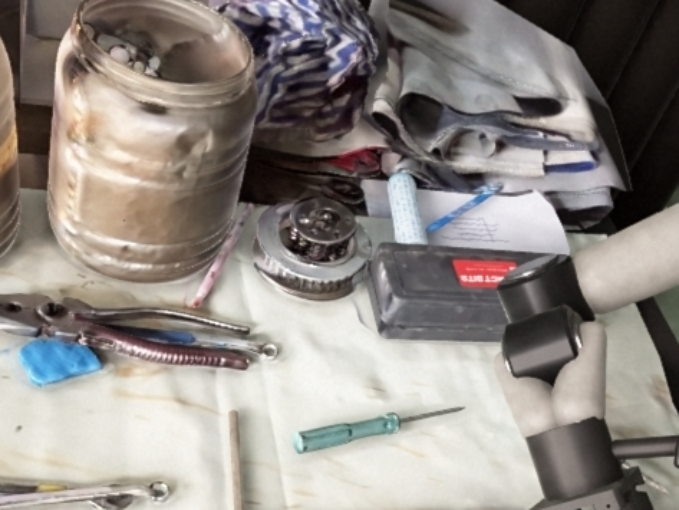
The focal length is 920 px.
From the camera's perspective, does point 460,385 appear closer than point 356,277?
Yes

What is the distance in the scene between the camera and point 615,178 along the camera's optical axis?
41.20 inches

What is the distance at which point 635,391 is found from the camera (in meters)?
0.837

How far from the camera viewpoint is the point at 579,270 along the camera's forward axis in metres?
0.695

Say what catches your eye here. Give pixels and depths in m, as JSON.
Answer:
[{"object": "silver clutch assembly", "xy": [313, 269], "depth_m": 0.809}]

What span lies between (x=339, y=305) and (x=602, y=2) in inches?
28.86

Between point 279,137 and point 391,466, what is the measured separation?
343mm

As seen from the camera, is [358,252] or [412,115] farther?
[412,115]

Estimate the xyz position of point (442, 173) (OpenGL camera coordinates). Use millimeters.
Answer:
(109, 85, -964)

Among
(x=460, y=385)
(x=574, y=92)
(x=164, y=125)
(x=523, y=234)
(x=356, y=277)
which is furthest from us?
(x=574, y=92)

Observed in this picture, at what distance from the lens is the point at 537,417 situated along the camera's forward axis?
61.4 centimetres

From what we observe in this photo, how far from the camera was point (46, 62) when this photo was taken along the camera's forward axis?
2.943ft

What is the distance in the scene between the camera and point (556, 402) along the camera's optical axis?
61.3 cm

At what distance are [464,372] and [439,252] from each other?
0.371ft

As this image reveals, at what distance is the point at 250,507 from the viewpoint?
0.660 m

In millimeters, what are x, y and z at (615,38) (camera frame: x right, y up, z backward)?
(404, 317, -1332)

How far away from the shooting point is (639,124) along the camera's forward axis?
1.460 metres

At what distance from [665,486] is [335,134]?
44.4 centimetres
